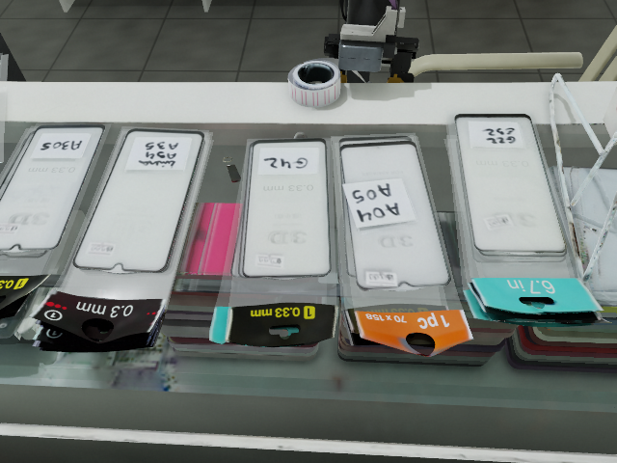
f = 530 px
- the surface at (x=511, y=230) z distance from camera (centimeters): 43
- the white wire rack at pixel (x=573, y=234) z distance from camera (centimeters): 42
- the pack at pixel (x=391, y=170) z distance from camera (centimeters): 48
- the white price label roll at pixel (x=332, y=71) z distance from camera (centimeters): 53
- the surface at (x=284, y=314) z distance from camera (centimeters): 39
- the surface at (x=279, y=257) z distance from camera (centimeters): 42
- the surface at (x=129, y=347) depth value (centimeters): 37
